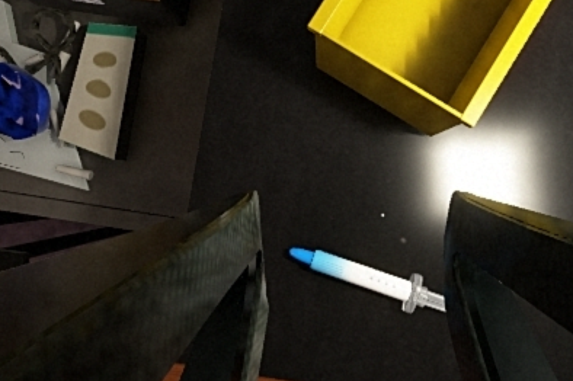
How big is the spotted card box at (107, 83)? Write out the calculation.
Real size ≈ 15.8 cm
Edges: (91, 151), (122, 26)
Size in the image = √((122 - 91)² + (151 - 26)²) = 129 px
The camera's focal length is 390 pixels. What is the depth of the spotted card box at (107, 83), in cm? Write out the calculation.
Distance from the camera = focal length × real size / size in the image = 390 × 15.8 / 129 = 47.8 cm
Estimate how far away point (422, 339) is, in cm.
30.5
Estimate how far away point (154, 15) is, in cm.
48.8
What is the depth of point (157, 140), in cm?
51.1
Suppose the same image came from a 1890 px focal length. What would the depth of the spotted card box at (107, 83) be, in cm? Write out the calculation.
Distance from the camera = focal length × real size / size in the image = 1890 × 15.8 / 129 = 231.5 cm
